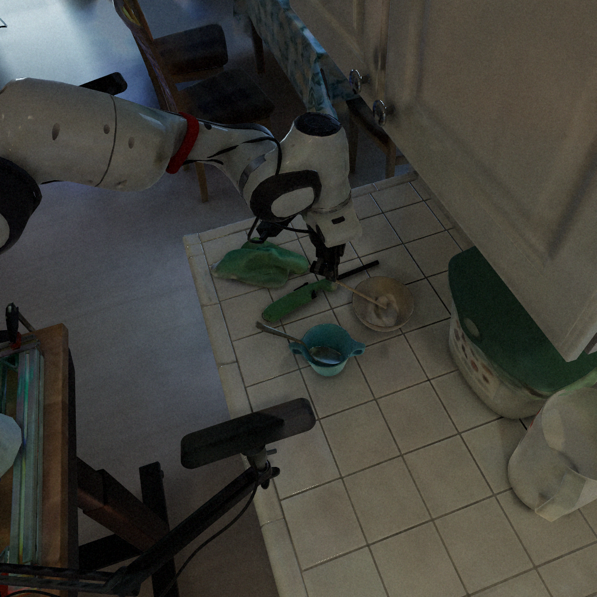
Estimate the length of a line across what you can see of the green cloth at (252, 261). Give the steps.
Real size: about 19.4 cm
Edge pixels: (225, 255), (304, 273)
Size in pixels = sqrt((304 - 225)^2 + (273 - 255)^2) = 81 px
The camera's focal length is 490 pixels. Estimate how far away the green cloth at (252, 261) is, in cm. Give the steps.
Depth = focal length * real size / size in pixels = 490 * 19.4 / 81 = 117.4 cm
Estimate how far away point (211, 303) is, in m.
1.09
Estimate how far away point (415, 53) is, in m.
0.51
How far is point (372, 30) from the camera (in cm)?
58.0
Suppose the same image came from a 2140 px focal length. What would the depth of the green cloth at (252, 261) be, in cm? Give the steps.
Depth = focal length * real size / size in pixels = 2140 * 19.4 / 81 = 512.5 cm
